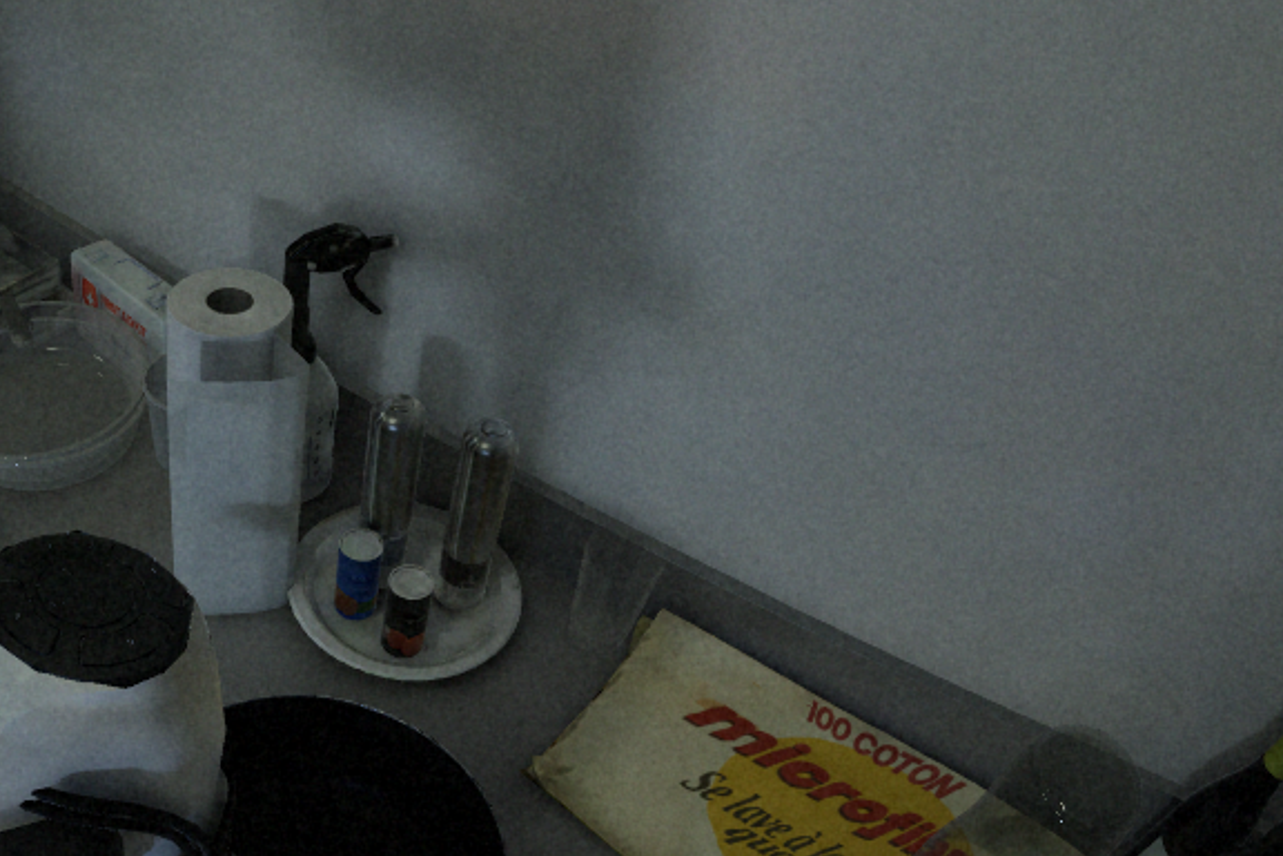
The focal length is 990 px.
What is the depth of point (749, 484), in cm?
85.3
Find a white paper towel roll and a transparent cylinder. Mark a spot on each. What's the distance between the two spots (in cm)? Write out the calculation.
White paper towel roll: pixel (228, 431), depth ≈ 76.8 cm
Transparent cylinder: pixel (480, 446), depth ≈ 83.2 cm
Gap in the image plane ≈ 20.1 cm
Depth gap = 83.2 − 76.8 = 6.4 cm
Total distance = √(gap in the image plane² + depth gap²) = √(20.1² + 6.4²) = 21.1 cm
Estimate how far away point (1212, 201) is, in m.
0.561
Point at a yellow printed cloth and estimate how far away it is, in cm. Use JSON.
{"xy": [678, 745], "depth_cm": 83.1}
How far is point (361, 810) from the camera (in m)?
0.666
